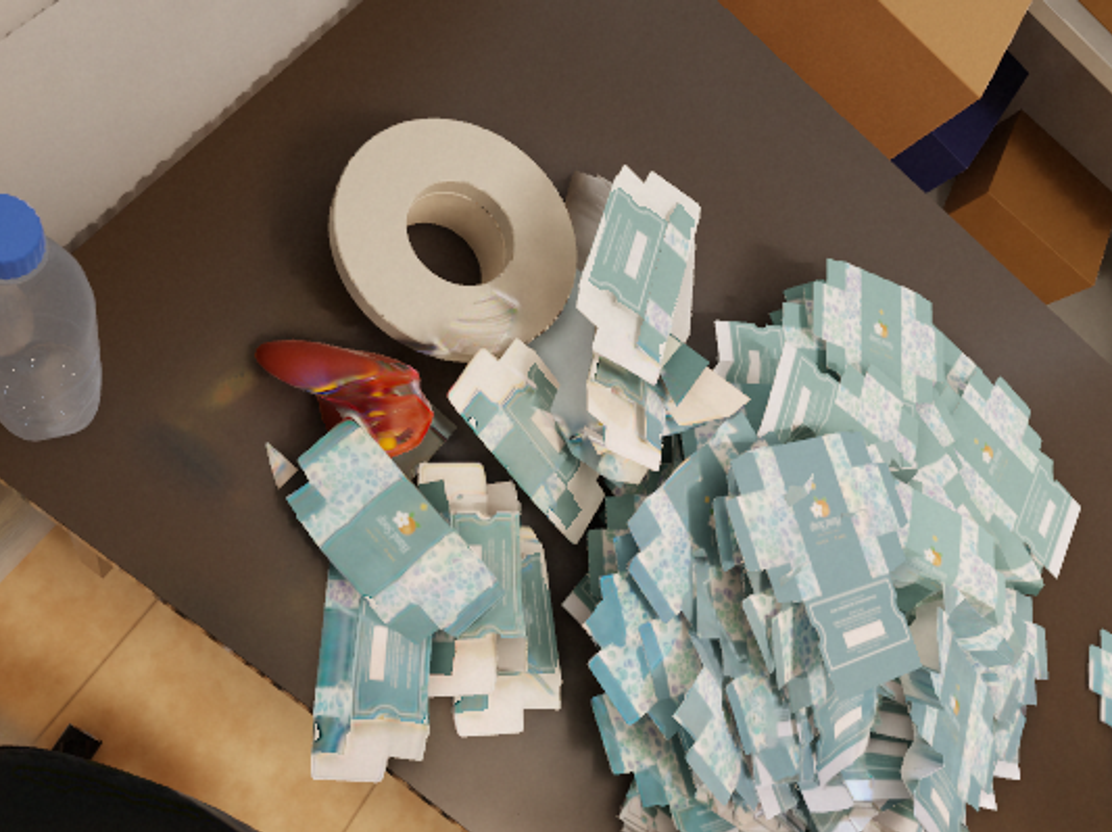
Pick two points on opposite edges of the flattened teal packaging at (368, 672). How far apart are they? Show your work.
True span ≈ 6.9 cm
Opposite edges: (317, 670), (429, 676)
Span in pixels = √((429 − 317)² + (676 − 670)²) = 112 px
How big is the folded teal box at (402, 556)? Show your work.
True span ≈ 14.8 cm
Opposite edges: (308, 450), (467, 630)
Span in pixels = √((467 − 308)² + (630 − 450)²) = 240 px
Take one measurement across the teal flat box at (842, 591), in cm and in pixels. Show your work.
True span ≈ 16.0 cm
Opposite edges: (792, 442), (874, 685)
Span in pixels = √((874 − 792)² + (685 − 442)²) = 256 px
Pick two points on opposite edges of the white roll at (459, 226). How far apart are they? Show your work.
True span ≈ 7.3 cm
Opposite edges: (421, 196), (504, 261)
Span in pixels = √((504 − 421)² + (261 − 196)²) = 105 px
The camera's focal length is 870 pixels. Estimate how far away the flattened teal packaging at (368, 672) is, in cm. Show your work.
Depth = focal length × true span / span in pixels = 870 × 6.9 / 112 = 53.6 cm
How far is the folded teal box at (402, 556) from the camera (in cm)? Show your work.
Depth = focal length × true span / span in pixels = 870 × 14.8 / 240 = 53.6 cm
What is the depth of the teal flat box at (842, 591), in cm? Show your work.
Depth = focal length × true span / span in pixels = 870 × 16.0 / 256 = 54.4 cm
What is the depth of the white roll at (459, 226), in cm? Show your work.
Depth = focal length × true span / span in pixels = 870 × 7.3 / 105 = 60.5 cm
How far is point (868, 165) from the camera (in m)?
0.83
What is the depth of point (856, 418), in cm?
65.2
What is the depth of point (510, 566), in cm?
55.9
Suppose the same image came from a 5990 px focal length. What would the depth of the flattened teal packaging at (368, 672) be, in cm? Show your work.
Depth = focal length × true span / span in pixels = 5990 × 6.9 / 112 = 369.0 cm
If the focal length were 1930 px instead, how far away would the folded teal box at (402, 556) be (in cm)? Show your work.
Depth = focal length × true span / span in pixels = 1930 × 14.8 / 240 = 119.0 cm
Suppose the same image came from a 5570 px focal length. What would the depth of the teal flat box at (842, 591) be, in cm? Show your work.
Depth = focal length × true span / span in pixels = 5570 × 16.0 / 256 = 348.1 cm
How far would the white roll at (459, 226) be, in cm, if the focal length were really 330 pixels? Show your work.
Depth = focal length × true span / span in pixels = 330 × 7.3 / 105 = 22.9 cm
